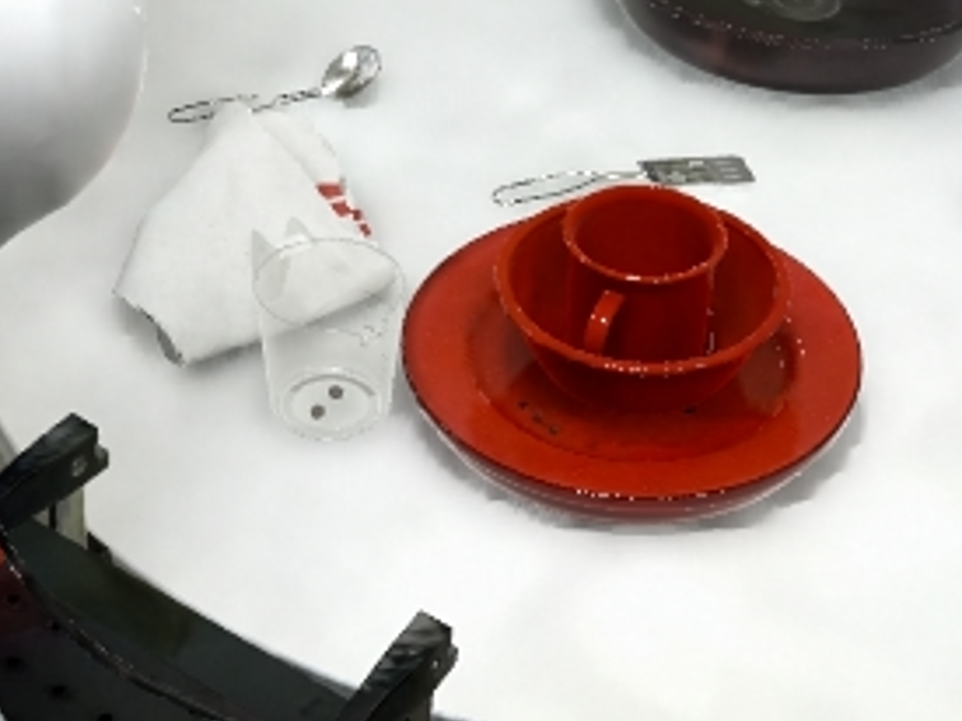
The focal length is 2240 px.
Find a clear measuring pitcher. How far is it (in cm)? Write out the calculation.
Location: (334, 285)
Edge pixels: (328, 238), (328, 440)
Size in pixels = 440 − 238 = 202 px
Real size ≈ 11.2 cm
Depth = focal length × real size ÷ size in pixels = 2240 × 11.2 ÷ 202 = 124.2 cm
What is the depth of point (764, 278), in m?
1.272
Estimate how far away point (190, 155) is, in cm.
146.4
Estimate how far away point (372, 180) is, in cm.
145.0
